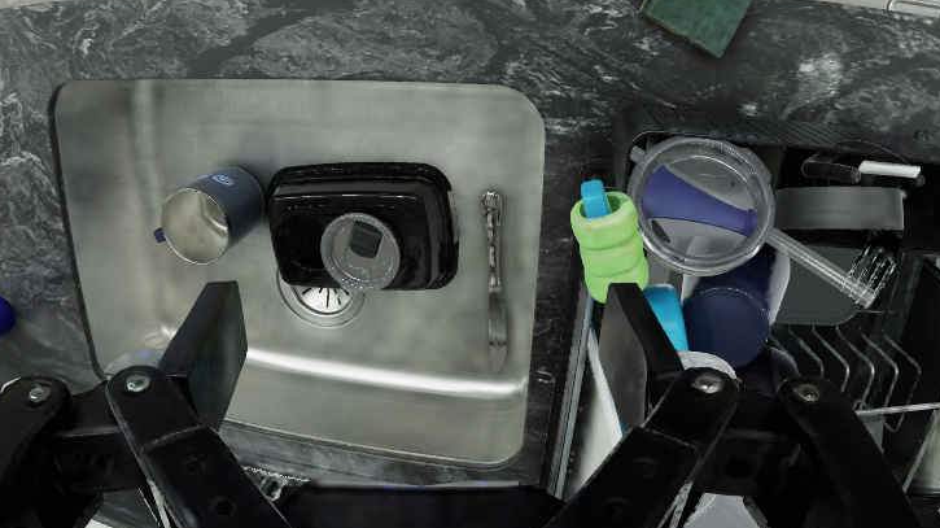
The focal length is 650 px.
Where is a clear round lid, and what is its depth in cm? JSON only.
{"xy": [362, 260], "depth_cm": 68.7}
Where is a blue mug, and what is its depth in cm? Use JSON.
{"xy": [213, 212], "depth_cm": 76.1}
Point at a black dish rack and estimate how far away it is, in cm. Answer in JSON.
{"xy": [918, 353], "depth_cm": 38.6}
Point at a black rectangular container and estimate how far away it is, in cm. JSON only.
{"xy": [307, 214], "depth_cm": 69.4}
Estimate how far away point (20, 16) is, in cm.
60.9
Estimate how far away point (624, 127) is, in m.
0.40
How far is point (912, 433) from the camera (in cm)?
36.9
